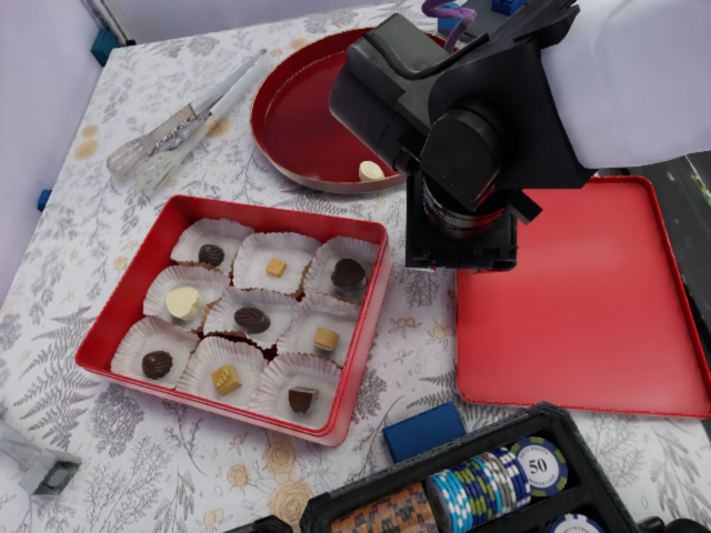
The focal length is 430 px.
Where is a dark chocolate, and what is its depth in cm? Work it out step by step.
Position in the image: (347, 271)
Edge pixels: (331, 275), (365, 275)
Apparent span = 365 − 331 = 34 px
Actual span ≈ 3.5 cm
Depth = focal length × actual span ÷ apparent span = 430 × 3.5 ÷ 34 = 44.3 cm
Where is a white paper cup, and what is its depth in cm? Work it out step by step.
Position in the image: (204, 285)
Edge pixels: (174, 325), (195, 266)
Apparent span = √((195 − 174)² + (325 − 266)²) = 63 px
Actual span ≈ 6.6 cm
Depth = focal length × actual span ÷ apparent span = 430 × 6.6 ÷ 63 = 45.0 cm
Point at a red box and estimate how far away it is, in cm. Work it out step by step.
Position in the image: (127, 293)
Edge pixels: (126, 268), (373, 340)
Apparent span = √((373 − 126)² + (340 − 268)²) = 257 px
Actual span ≈ 26.0 cm
Depth = focal length × actual span ÷ apparent span = 430 × 26.0 ÷ 257 = 43.5 cm
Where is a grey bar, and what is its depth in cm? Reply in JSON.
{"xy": [42, 472], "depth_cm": 37.0}
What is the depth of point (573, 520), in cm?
28.5
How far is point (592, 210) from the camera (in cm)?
45.5
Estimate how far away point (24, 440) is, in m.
0.40
